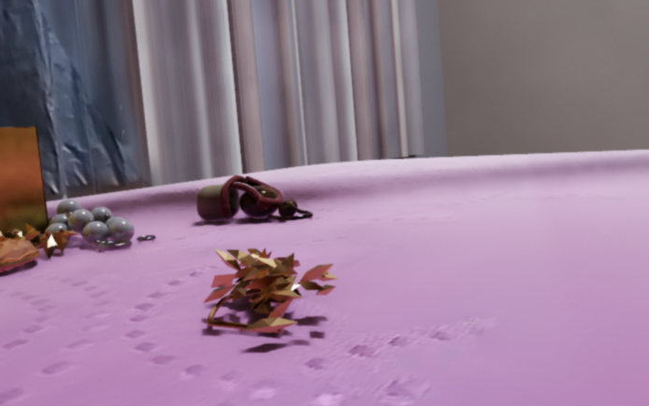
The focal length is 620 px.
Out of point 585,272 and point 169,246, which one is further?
point 169,246

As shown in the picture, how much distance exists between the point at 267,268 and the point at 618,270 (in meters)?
0.072

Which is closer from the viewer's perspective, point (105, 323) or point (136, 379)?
point (136, 379)

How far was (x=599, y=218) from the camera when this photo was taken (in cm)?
18.6

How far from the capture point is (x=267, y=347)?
10.1 centimetres

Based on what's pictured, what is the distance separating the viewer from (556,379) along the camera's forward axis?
3.07 inches

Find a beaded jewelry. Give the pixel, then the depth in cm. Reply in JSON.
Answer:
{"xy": [226, 201], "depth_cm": 24.2}

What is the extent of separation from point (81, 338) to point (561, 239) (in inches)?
4.60

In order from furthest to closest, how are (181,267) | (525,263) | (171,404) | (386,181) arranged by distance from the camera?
1. (386,181)
2. (181,267)
3. (525,263)
4. (171,404)

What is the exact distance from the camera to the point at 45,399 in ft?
0.292

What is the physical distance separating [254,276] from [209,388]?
0.098 feet

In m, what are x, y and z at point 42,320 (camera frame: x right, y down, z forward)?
(-0.056, 0.023, 0.129)

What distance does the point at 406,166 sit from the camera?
0.473 metres

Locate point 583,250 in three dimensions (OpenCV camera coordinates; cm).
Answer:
(6.3, 1.2, 14.7)

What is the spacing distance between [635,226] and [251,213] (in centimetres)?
13.7

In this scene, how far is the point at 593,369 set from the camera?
8.0 cm

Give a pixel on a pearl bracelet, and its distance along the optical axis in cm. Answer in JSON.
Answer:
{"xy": [69, 213], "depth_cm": 22.2}

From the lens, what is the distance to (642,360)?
0.081 meters

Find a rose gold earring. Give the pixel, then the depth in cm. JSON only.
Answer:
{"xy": [269, 283], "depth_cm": 11.1}

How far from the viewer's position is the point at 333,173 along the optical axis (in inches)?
18.29
